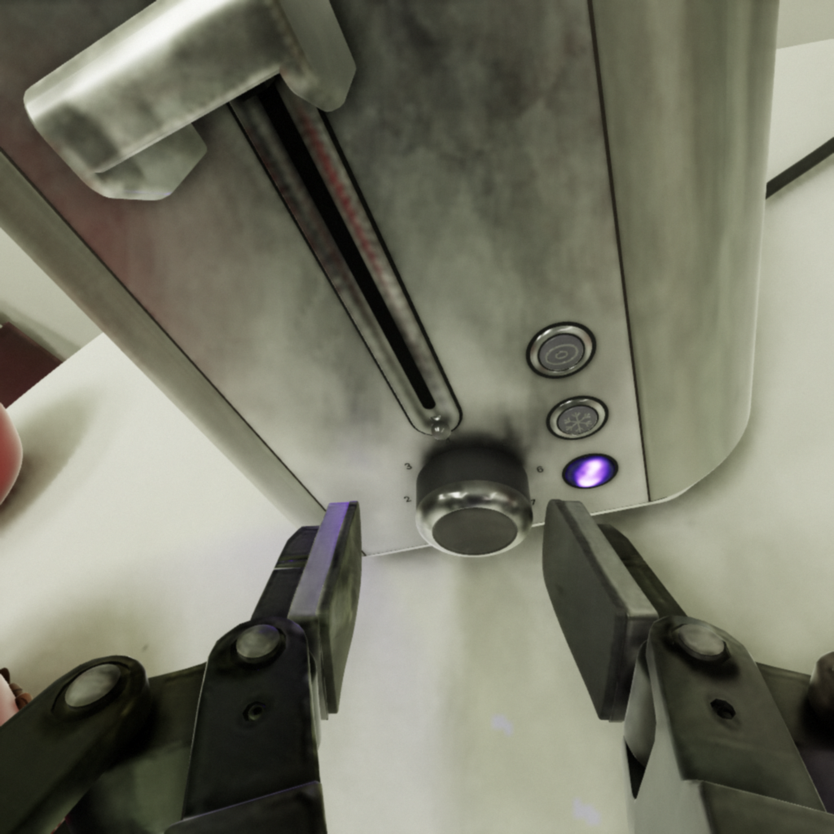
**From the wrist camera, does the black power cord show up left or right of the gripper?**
Right, that's it.

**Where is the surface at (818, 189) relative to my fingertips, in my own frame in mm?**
Move the gripper 162 millimetres to the right, 89 millimetres up and 121 millimetres forward.

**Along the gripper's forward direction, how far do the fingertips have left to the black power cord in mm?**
It's 120 millimetres.

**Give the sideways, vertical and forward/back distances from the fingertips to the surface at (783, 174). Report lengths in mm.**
To get to the surface at (783, 174): 146 millimetres to the right, 95 millimetres up and 121 millimetres forward.

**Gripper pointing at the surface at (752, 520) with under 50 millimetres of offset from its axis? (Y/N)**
N

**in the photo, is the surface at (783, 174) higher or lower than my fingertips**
In the photo, the surface at (783, 174) appears higher than the fingertips.

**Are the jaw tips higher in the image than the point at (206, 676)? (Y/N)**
Y.

